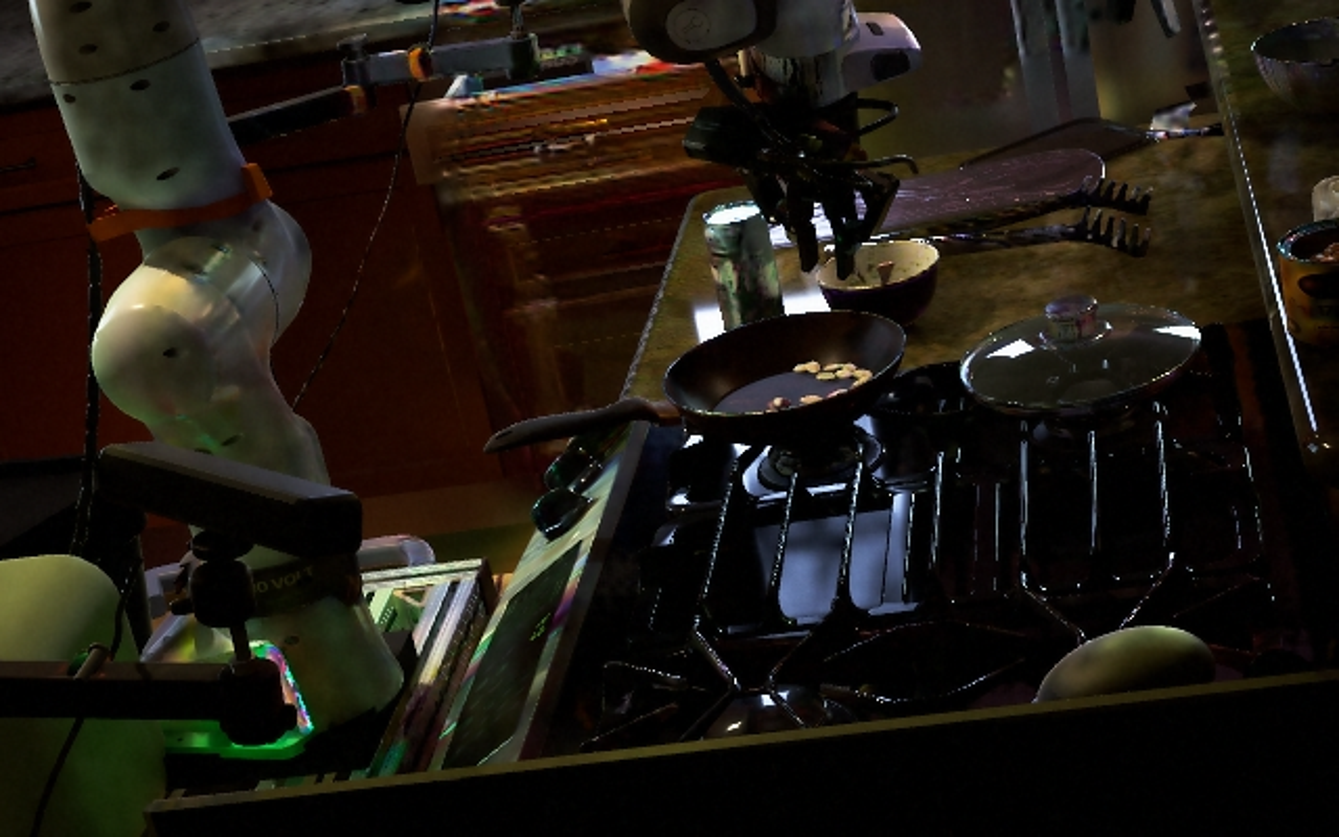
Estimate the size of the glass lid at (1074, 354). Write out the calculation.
Actual size ≈ 19.1 cm
Edge pixels: (960, 363), (1200, 346)
Apparent size = √((1200 - 960)² + (363 - 346)²) = 241 px
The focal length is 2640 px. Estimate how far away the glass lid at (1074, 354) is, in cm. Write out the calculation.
Distance from the camera = focal length · actual size / apparent size = 2640 · 19.1 / 241 = 209.2 cm
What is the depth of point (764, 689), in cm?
174.3
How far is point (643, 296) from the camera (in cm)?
414.2
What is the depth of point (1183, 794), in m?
1.186
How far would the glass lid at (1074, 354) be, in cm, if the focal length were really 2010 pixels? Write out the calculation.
Distance from the camera = focal length · actual size / apparent size = 2010 · 19.1 / 241 = 159.3 cm
